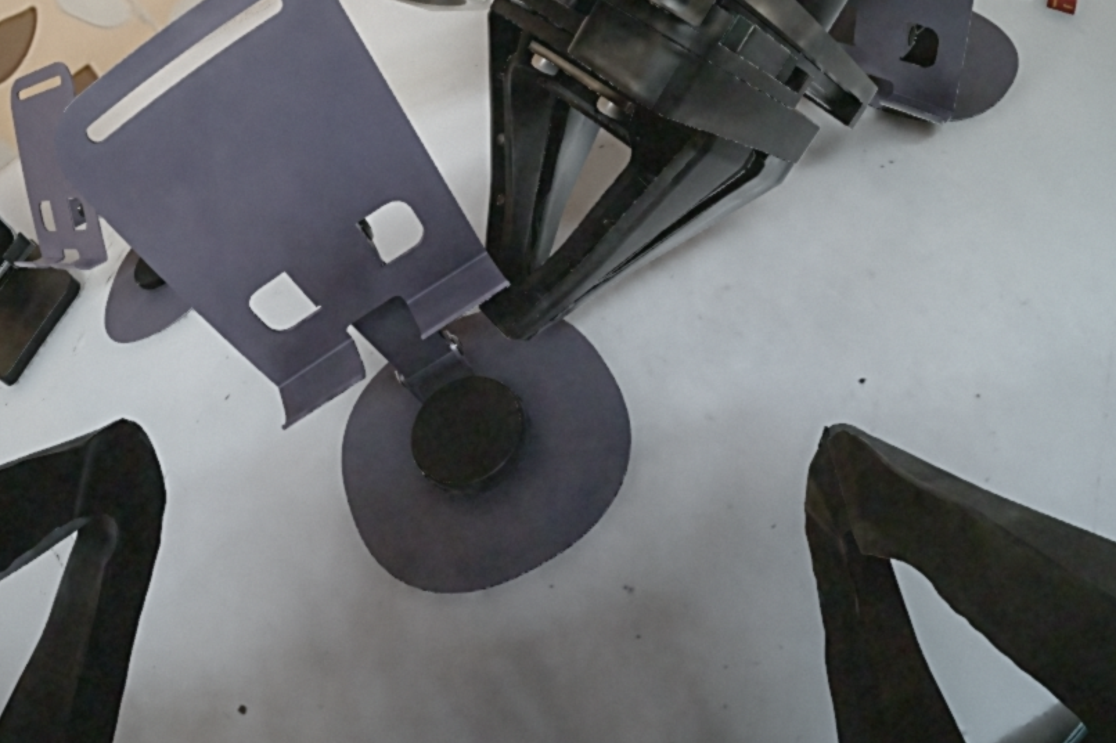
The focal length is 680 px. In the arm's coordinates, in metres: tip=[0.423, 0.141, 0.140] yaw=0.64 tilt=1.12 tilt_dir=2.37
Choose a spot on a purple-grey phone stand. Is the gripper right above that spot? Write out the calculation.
Purple-grey phone stand: at (191, 179)
Going straight down, the gripper lands at: (602, 592)
Gap right in the image ≈ -0.048 m
Gap up in the image ≈ 0.051 m
Image right, in the arm's axes = (cos(yaw), sin(yaw)) = (cos(0.64), sin(0.64)) = (0.802, 0.597)
Image up, in the arm's axes = (-sin(yaw), cos(yaw)) = (-0.597, 0.802)
Move = gap right · image right + gap up · image up = -0.048 · (0.802, 0.597) + 0.051 · (-0.597, 0.802) = (-0.069, 0.012) m
Goal = tip + move = (0.423, 0.141) + (-0.069, 0.012) = (0.354, 0.153) m
Distance to move = √((-0.069)² + 0.012²) = 0.070 m
Lined up (within 0.02 m)? 0.070 ≥ 0.02, so no
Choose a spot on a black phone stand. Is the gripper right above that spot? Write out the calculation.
Black phone stand: at (15, 309)
Going straight down, the gripper lands at: (602, 592)
Gap right in the image ≈ -0.325 m
Gap up in the image ≈ 0.148 m
Image right, in the arm's axes = (cos(yaw), sin(yaw)) = (cos(0.64), sin(0.64)) = (0.802, 0.597)
Image up, in the arm's axes = (-sin(yaw), cos(yaw)) = (-0.597, 0.802)
Move = gap right · image right + gap up · image up = -0.325 · (0.802, 0.597) + 0.148 · (-0.597, 0.802) = (-0.349, -0.075) m
Goal = tip + move = (0.423, 0.141) + (-0.349, -0.075) = (0.074, 0.066) m
Distance to move = √((-0.349)² + (-0.075)²) = 0.357 m
Lined up (within 0.02 m)? 0.357 ≥ 0.02, so no
